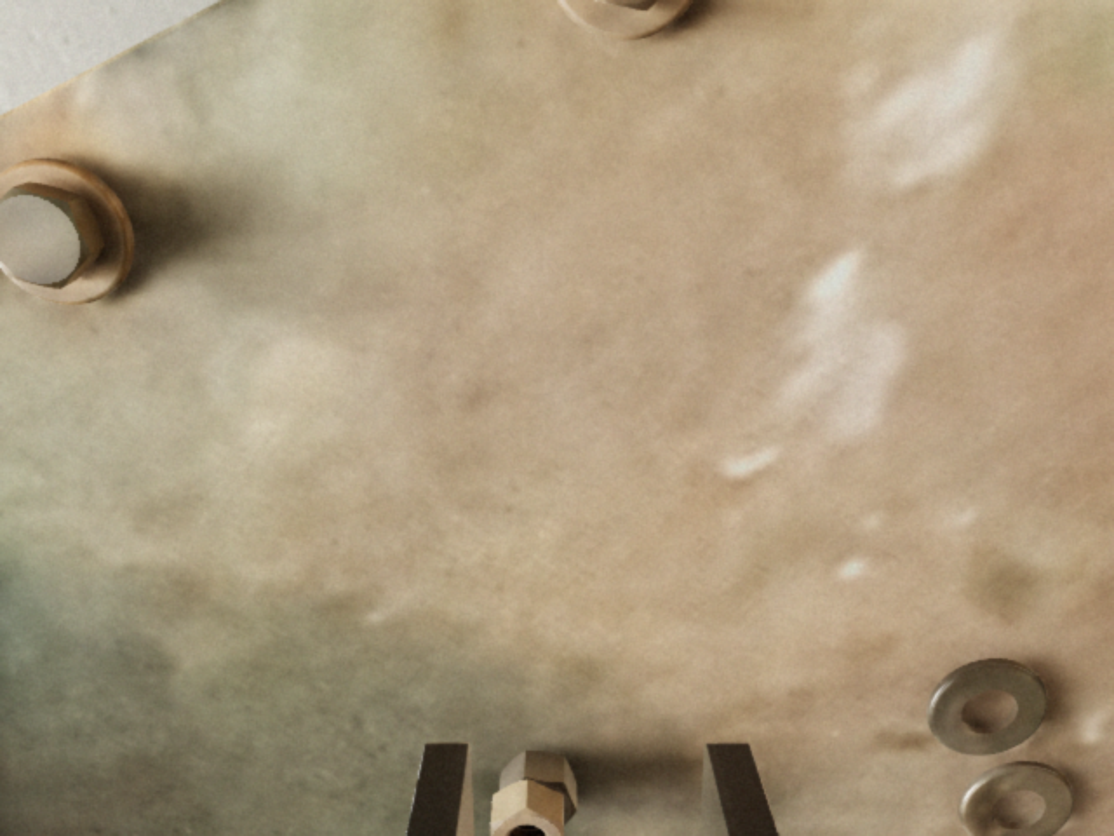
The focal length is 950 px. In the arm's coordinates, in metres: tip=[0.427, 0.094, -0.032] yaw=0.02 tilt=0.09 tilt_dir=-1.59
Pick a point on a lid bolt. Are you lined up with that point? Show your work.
Lid bolt: pixel (32, 235)
Spot straight below the gripper: (582, 627)
Offset right in the image ≈ -0.086 m
Offset up in the image ≈ 0.079 m
Image right, in the arm's axes = (cos(yaw), sin(yaw)) = (cos(0.02), sin(0.02)) = (1.000, 0.020)
Image up, in the arm's axes = (-sin(yaw), cos(yaw)) = (-0.020, 1.000)
Move = offset right × image right + offset up × image up = -0.086 × (1.000, 0.020) + 0.079 × (-0.020, 1.000) = (-0.088, 0.077) m
New position = tip + move = (0.427, 0.094) + (-0.088, 0.077) = (0.339, 0.171) m
Distance to move = √((-0.088)² + 0.077²) = 0.117 m
Lined up (within 0.02 m)? 0.117 ≥ 0.02, so no
